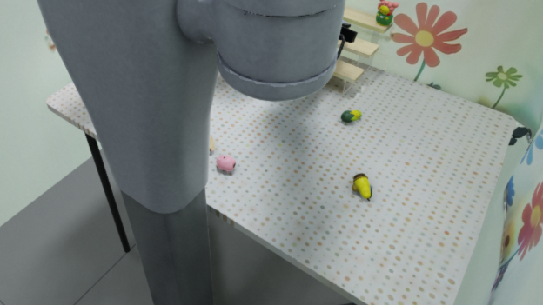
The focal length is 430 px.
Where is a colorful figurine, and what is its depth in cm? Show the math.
Location: (385, 12)
Edge pixels: (380, 25), (389, 1)
Span in pixels = sqrt((389 - 380)^2 + (25 - 1)^2) = 26 px
Real span ≈ 6.1 cm
Distance from the camera = focal length * real span / span in pixels = 430 * 6.1 / 26 = 100.9 cm
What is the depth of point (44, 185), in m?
1.307
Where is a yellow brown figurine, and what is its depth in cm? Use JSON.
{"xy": [358, 184], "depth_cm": 85.4}
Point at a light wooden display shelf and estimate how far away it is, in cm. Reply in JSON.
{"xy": [349, 69], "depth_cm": 106.7}
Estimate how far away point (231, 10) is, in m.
0.351
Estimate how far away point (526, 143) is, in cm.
103.9
